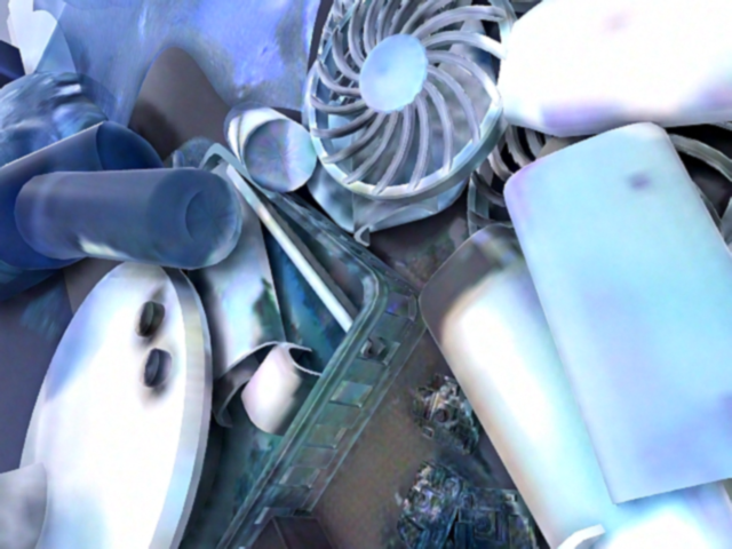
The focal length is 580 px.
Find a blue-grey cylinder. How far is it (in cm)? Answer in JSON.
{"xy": [146, 213], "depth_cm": 17.4}
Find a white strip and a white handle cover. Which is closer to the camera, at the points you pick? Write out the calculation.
White strip: at (302, 254), depth: about 18.3 cm
White handle cover: at (665, 392), depth: about 8.8 cm
Comparison: 8.8 < 18.3
Answer: white handle cover
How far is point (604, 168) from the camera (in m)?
0.10
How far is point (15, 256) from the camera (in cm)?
25.9
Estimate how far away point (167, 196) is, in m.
0.17
